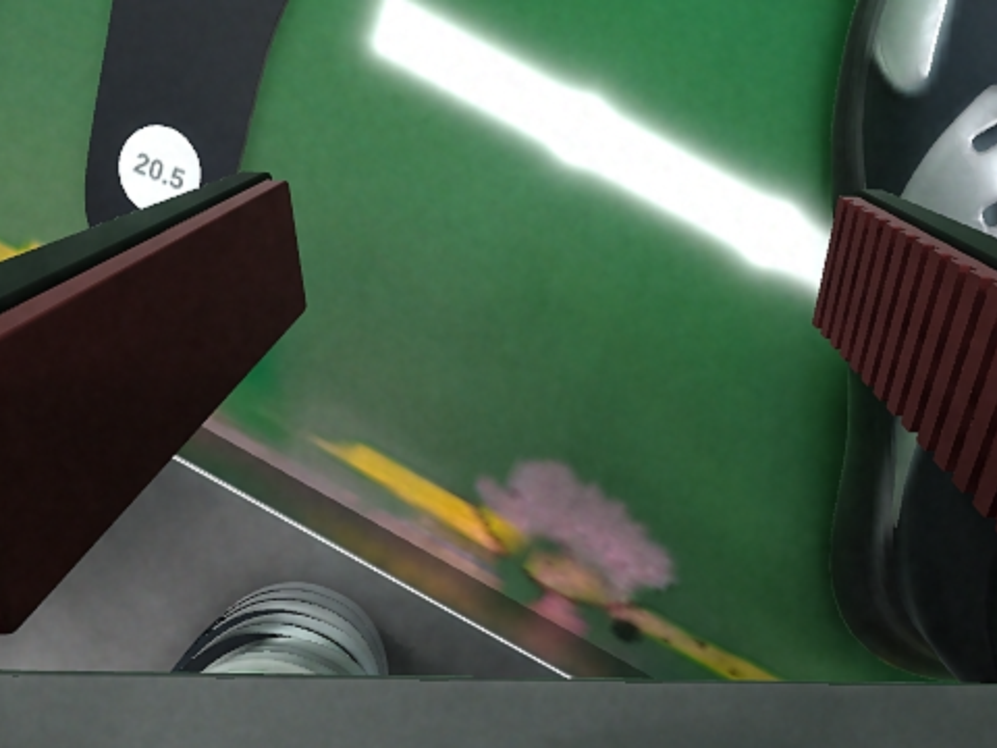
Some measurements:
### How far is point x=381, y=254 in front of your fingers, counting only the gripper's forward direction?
10.6 cm

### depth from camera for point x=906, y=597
18.7 cm

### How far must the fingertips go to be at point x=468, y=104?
12.1 cm

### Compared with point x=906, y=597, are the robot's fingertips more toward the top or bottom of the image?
Top

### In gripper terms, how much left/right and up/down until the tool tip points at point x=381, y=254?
6.1 cm left; 3.5 cm down

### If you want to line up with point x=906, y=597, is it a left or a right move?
Right

